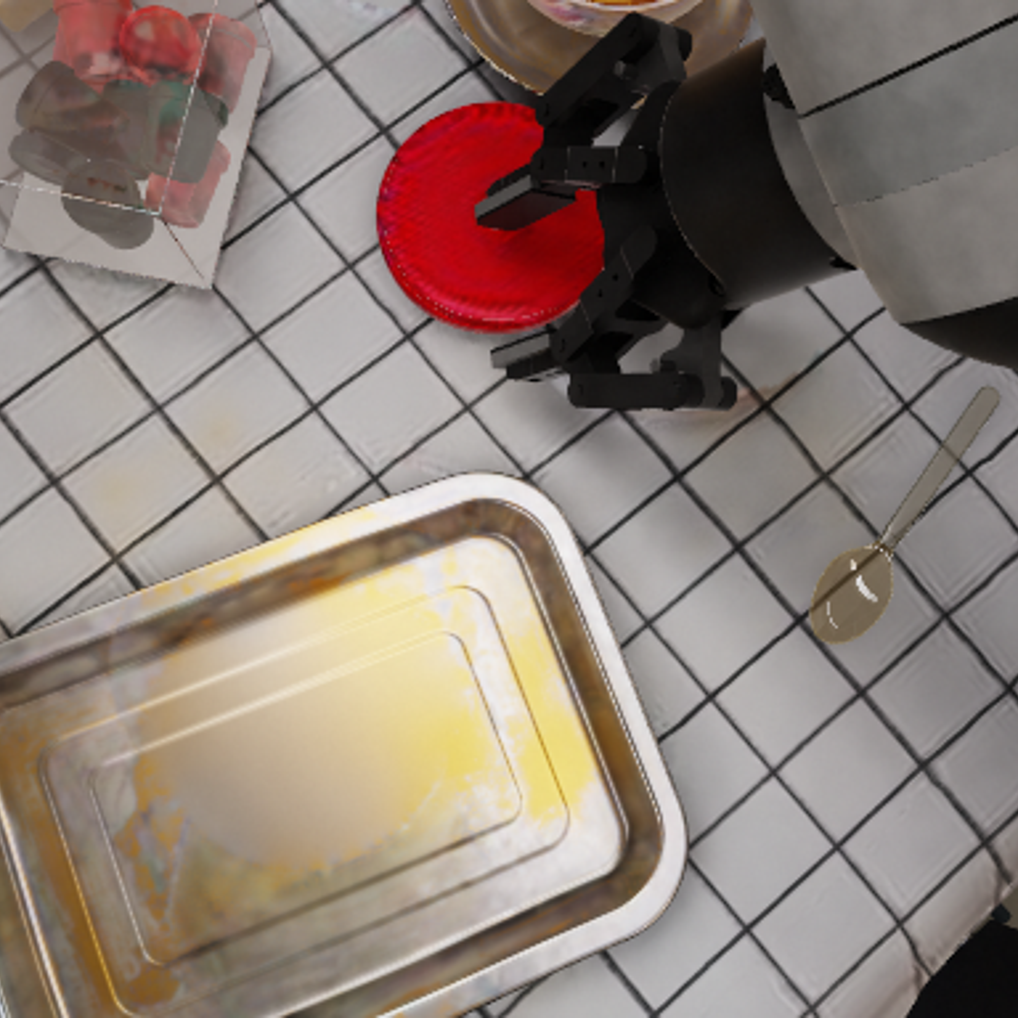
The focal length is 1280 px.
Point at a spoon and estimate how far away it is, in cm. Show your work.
Location: (857, 597)
Opposite edges: (821, 639), (989, 387)
Size in the image = √((989 - 821)² + (639 - 387)²) = 303 px
Physical size ≈ 13.1 cm
Distance = focal length × physical size / size in the image = 1280 × 13.1 / 303 = 55.3 cm
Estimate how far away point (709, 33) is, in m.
0.56
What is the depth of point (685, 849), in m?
0.48
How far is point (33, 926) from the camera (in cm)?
47.0
